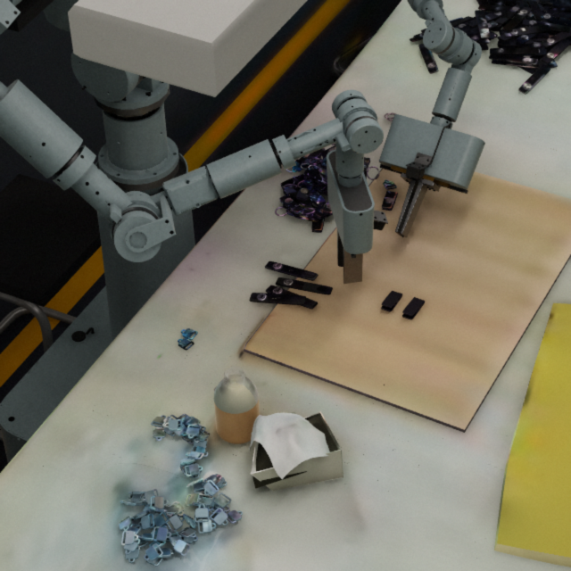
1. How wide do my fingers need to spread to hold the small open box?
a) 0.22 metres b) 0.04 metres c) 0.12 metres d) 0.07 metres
c) 0.12 metres
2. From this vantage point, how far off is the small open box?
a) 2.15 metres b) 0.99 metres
a) 2.15 metres
